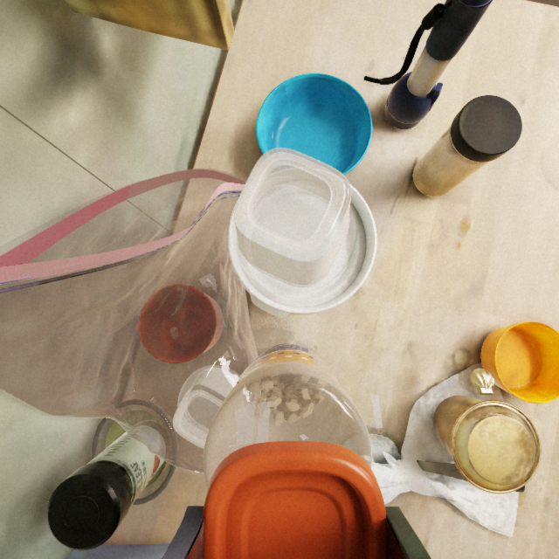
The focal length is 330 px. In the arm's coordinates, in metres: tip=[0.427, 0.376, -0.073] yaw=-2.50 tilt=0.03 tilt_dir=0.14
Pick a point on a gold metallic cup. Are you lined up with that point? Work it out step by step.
Gold metallic cup: pixel (496, 457)
Where the gripper would land: (293, 494)
Offset right in the picture ≈ 0.165 m
Offset up in the picture ≈ -0.035 m (measured in the arm's xy plane; from this camera angle, the point appears above the landing spot)
Picture right, in the arm's axes = (cos(yaw), sin(yaw)) = (cos(-2.50), sin(-2.50)) = (-0.801, -0.598)
Picture up, in the arm's axes = (-sin(yaw), cos(yaw)) = (0.598, -0.801)
Move = offset right × picture right + offset up × picture up = 0.165 × (-0.801, -0.598) + (-0.035) × (0.598, -0.801) = (-0.153, -0.071) m
Target = tip + move = (0.427, 0.376) + (-0.153, -0.071) = (0.274, 0.305) m
Length of the move = √((-0.153)² + (-0.071)²) = 0.169 m
Lined up (within 0.02 m)? 0.169 ≥ 0.02, so no
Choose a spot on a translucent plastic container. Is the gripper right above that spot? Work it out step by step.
Translucent plastic container: pixel (314, 223)
Where the gripper would land: (293, 494)
Offset right in the picture ≈ 0.010 m
Offset up in the picture ≈ 0.121 m
Picture right, in the arm's axes = (cos(yaw), sin(yaw)) = (cos(-2.50), sin(-2.50)) = (-0.801, -0.598)
Picture up, in the arm's axes = (-sin(yaw), cos(yaw)) = (0.598, -0.801)
Move = offset right × picture right + offset up × picture up = 0.010 × (-0.801, -0.598) + 0.121 × (0.598, -0.801) = (0.064, -0.103) m
Target = tip + move = (0.427, 0.376) + (0.064, -0.103) = (0.491, 0.273) m
Length of the move = √(0.064² + (-0.103)²) = 0.121 m
Lined up (within 0.02 m)? 0.121 ≥ 0.02, so no
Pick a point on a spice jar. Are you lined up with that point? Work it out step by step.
Spice jar: pixel (432, 166)
Where the gripper would land: (293, 494)
Offset right in the picture ≈ 0.136 m
Offset up in the picture ≈ 0.220 m
Picture right, in the arm's axes = (cos(yaw), sin(yaw)) = (cos(-2.50), sin(-2.50)) = (-0.801, -0.598)
Picture up, in the arm's axes = (-sin(yaw), cos(yaw)) = (0.598, -0.801)
Move = offset right × picture right + offset up × picture up = 0.136 × (-0.801, -0.598) + 0.220 × (0.598, -0.801) = (0.023, -0.258) m
Target = tip + move = (0.427, 0.376) + (0.023, -0.258) = (0.450, 0.118) m
Length of the move = √(0.023² + (-0.258)²) = 0.259 m
Lined up (within 0.02 m)? 0.259 ≥ 0.02, so no
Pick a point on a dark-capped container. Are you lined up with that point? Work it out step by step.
Dark-capped container: pixel (79, 527)
Where the gripper would land: (293, 494)
Offset right in the picture ≈ -0.143 m
Offset up in the picture ≈ -0.061 m
Picture right, in the arm's axes = (cos(yaw), sin(yaw)) = (cos(-2.50), sin(-2.50)) = (-0.801, -0.598)
Picture up, in the arm's axes = (-sin(yaw), cos(yaw)) = (0.598, -0.801)
Move = offset right × picture right + offset up × picture up = -0.143 × (-0.801, -0.598) + (-0.061) × (0.598, -0.801) = (0.078, 0.134) m
Target = tip + move = (0.427, 0.376) + (0.078, 0.134) = (0.505, 0.510) m
Length of the move = √(0.078² + 0.134²) = 0.155 m
Lined up (within 0.02 m)? 0.155 ≥ 0.02, so no
